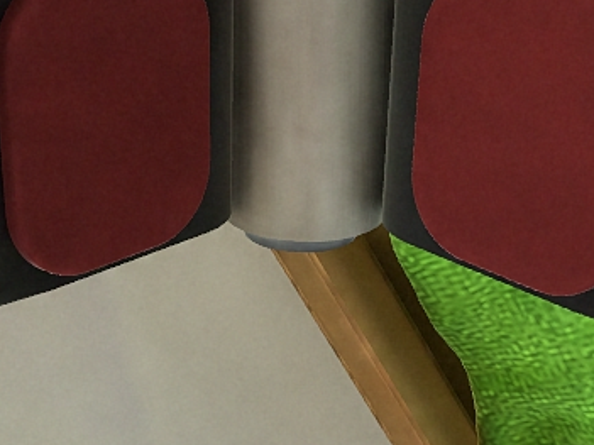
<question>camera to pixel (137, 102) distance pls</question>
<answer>Close to 12.5 centimeters.</answer>
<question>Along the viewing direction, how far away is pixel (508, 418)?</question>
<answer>24.7 centimeters from the camera.</answer>
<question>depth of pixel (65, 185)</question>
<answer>It's about 12.0 centimeters away.</answer>
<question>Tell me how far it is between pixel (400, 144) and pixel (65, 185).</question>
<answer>Roughly 4.4 centimeters in a straight line.</answer>
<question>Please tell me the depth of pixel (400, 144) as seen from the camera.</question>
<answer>14.0 centimeters or so.</answer>
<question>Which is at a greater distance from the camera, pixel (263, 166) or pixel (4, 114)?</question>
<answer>Pixel (263, 166) sits farther back.</answer>
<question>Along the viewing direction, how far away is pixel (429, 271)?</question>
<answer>Around 22.8 centimeters.</answer>
